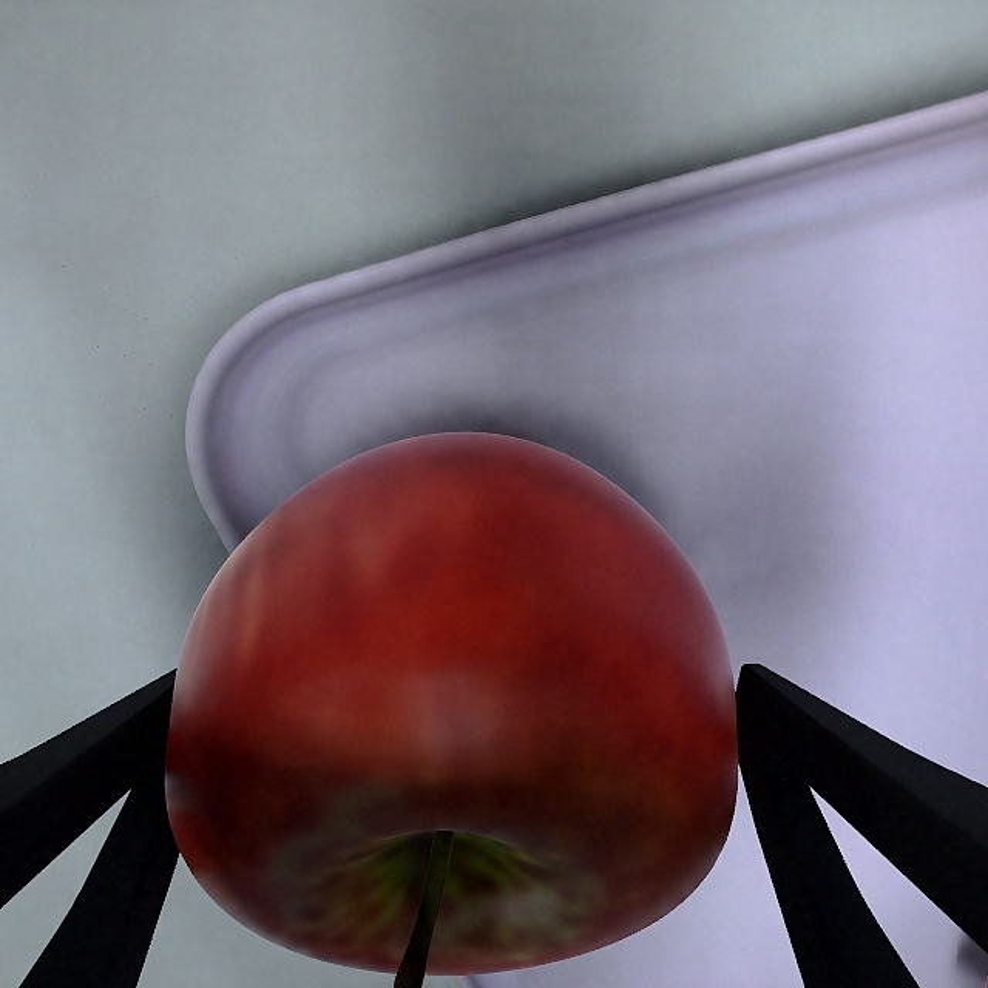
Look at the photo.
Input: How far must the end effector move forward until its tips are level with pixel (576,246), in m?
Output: 0.023 metres
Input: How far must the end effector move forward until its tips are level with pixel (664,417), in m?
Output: 0.032 metres
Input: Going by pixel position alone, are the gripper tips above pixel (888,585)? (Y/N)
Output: N
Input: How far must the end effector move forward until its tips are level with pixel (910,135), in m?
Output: 0.020 metres
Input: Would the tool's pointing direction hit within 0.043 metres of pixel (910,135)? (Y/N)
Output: N
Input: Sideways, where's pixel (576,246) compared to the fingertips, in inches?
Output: 0.7 inches to the right
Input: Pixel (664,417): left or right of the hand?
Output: right
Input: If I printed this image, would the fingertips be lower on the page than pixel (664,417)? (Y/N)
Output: Y
